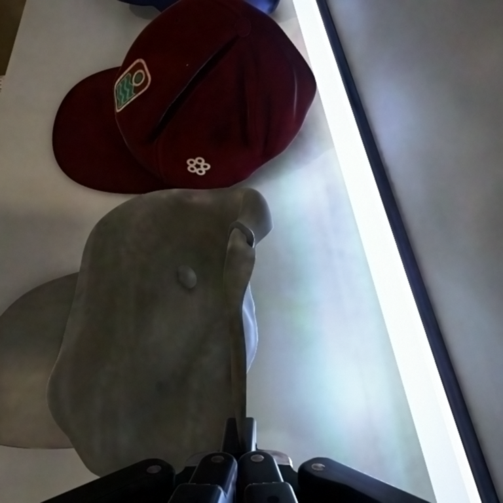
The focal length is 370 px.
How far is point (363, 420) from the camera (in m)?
0.30
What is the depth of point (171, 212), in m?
0.24
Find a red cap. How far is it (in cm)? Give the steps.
Position in the image: (178, 128)
Edges: (94, 189), (283, 30)
Apparent size = sqrt((283 - 94)^2 + (189 - 30)^2) = 247 px
Actual size: about 24.2 cm
Distance = focal length * actual size / apparent size = 370 * 24.2 / 247 = 36.3 cm
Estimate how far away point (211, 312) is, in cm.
22.8
